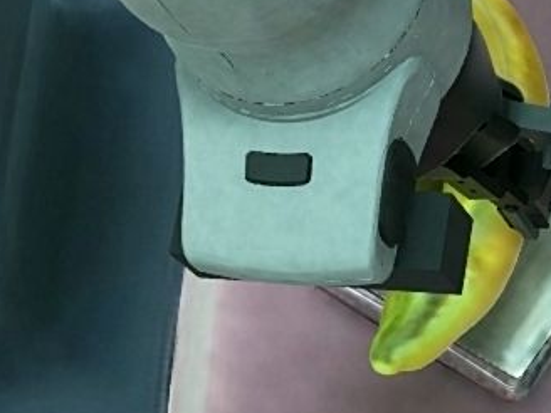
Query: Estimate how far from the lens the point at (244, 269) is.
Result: Around 69 centimeters
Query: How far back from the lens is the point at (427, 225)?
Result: Around 69 centimeters
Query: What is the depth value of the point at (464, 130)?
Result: Around 74 centimeters
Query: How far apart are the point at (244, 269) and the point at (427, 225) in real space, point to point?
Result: Around 6 centimeters
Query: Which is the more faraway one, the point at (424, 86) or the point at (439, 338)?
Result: The point at (439, 338)
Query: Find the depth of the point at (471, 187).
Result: Around 80 centimeters
